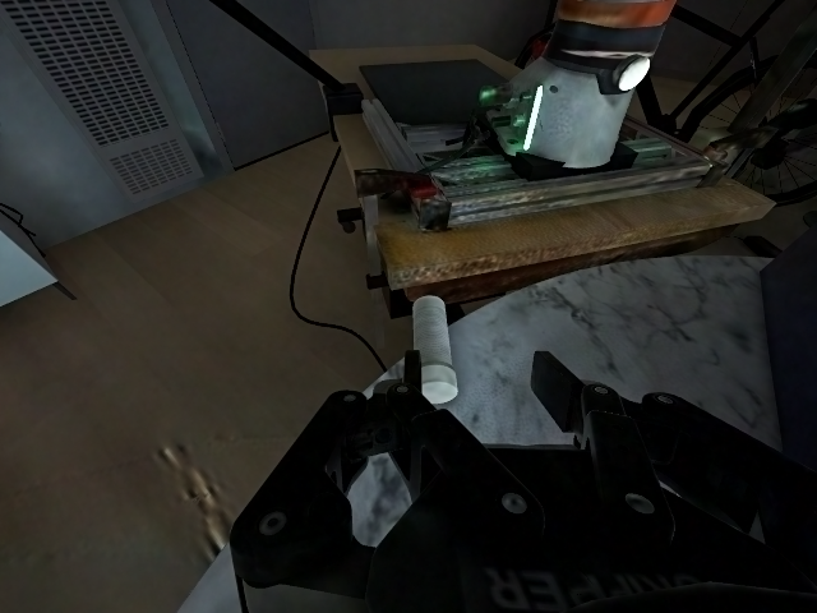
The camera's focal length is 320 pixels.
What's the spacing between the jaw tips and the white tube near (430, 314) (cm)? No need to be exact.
10
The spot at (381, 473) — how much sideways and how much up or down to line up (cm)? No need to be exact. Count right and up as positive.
-5, -9
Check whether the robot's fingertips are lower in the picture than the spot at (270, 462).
no
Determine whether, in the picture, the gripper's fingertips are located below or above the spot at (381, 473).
above
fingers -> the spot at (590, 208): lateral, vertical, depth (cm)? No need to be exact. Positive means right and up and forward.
24, 9, 34
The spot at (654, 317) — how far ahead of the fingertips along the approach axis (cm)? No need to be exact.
13
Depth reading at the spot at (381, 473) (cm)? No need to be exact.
21
